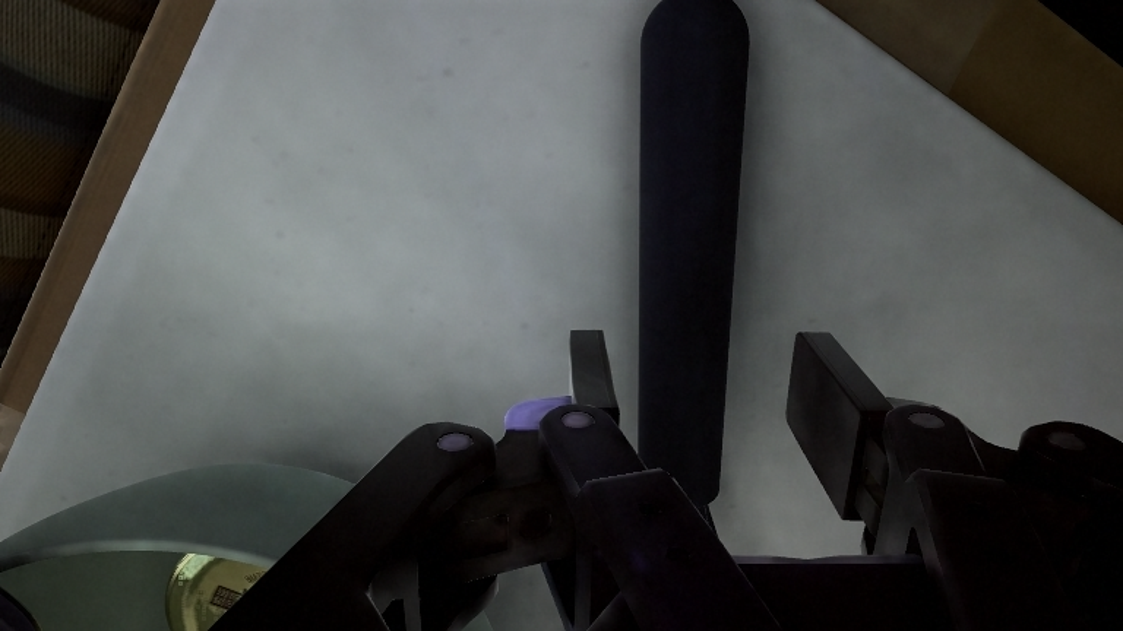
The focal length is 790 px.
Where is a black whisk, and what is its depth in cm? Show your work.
Position in the image: (693, 155)
Endpoints: (639, 266), (733, 268)
Size in the image = sqrt((733 - 639)**2 + (268 - 266)**2) = 94 px
True size ~ 2.2 cm
Distance from the camera = focal length * true size / size in the image = 790 * 2.2 / 94 = 18.5 cm
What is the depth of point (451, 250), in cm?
20.6
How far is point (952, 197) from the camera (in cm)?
20.1
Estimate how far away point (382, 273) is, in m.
0.208
